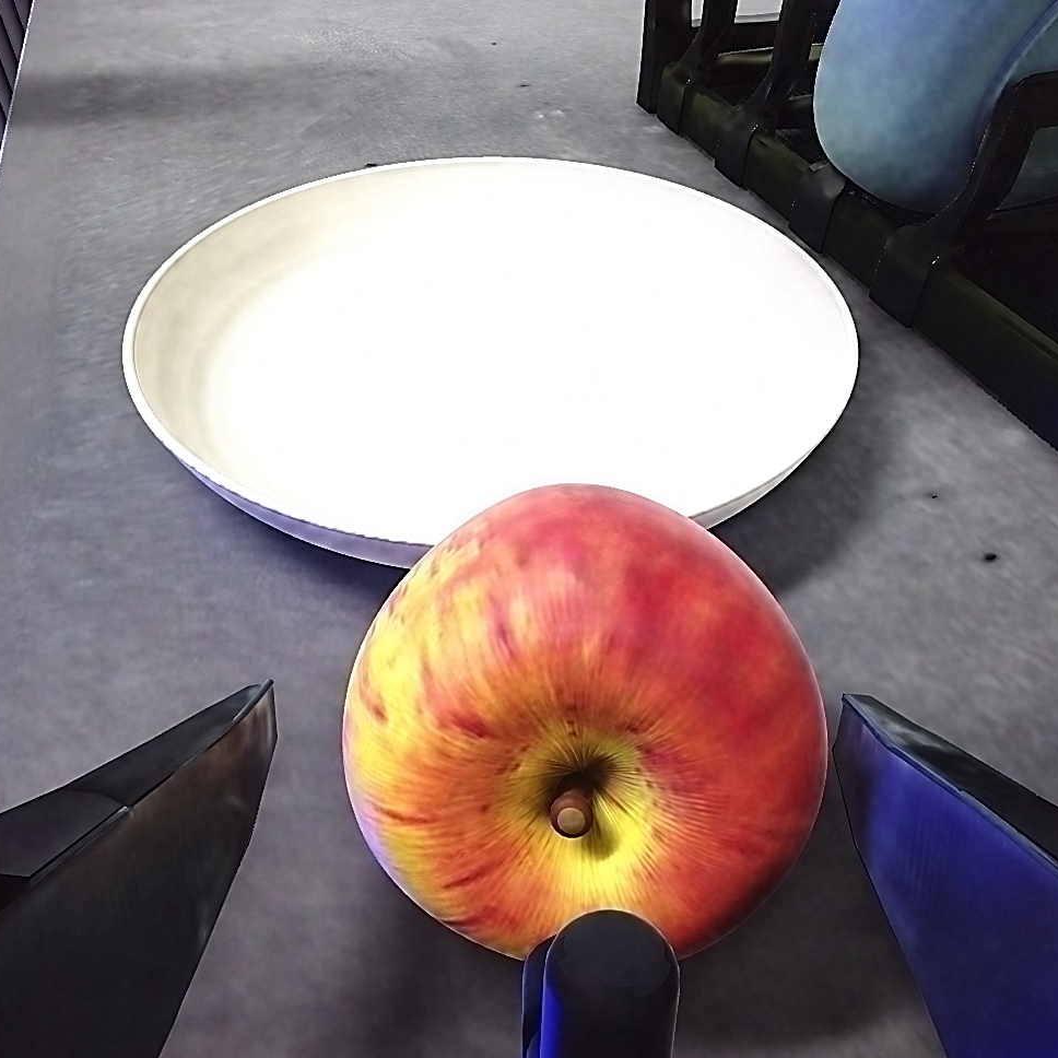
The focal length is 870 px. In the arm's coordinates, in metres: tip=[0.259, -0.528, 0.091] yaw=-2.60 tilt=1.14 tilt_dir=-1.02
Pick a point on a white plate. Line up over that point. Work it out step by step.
White plate: at (304, 354)
Where the gripper would land: (549, 829)
Gap right in the image ≈ -0.075 m
Gap up in the image ≈ 0.153 m
Image right, in the arm's axes = (cos(yaw), sin(yaw)) = (cos(-2.60), sin(-2.60)) = (-0.857, -0.516)
Image up, in the arm's axes = (-sin(yaw), cos(yaw)) = (0.516, -0.857)
Move = gap right × image right + gap up × image up = -0.075 × (-0.857, -0.516) + 0.153 × (0.516, -0.857) = (0.143, -0.092) m
New position = tip + move = (0.259, -0.528) + (0.143, -0.092) = (0.402, -0.620) m
Length of the move = √(0.143² + (-0.092)²) = 0.170 m
Already lined up (within 0.02 m)? 0.170 ≥ 0.02, so no
